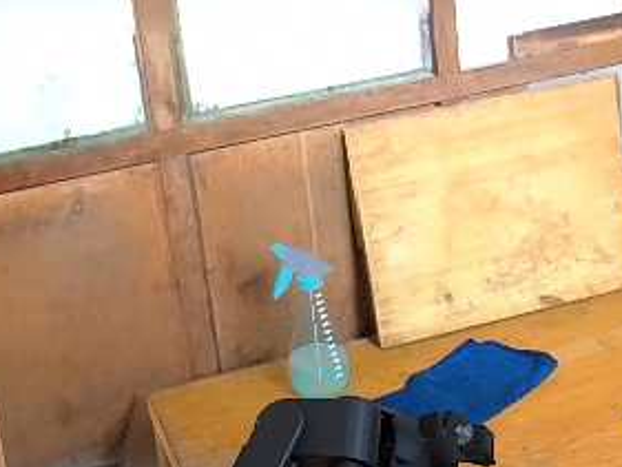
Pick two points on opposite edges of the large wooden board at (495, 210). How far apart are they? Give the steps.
Actual span ≈ 29.9 cm
Edge pixels: (473, 101), (516, 314)
Span in the image = √((516 − 473)² + (314 − 101)²) = 217 px
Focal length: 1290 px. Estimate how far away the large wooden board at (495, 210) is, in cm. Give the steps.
Distance from the camera = focal length × actual span / span in the image = 1290 × 29.9 / 217 = 177.7 cm
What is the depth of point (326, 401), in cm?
121.6
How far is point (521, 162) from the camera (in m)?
1.758
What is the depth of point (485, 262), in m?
1.749
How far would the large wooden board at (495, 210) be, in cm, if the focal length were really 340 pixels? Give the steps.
Distance from the camera = focal length × actual span / span in the image = 340 × 29.9 / 217 = 46.8 cm
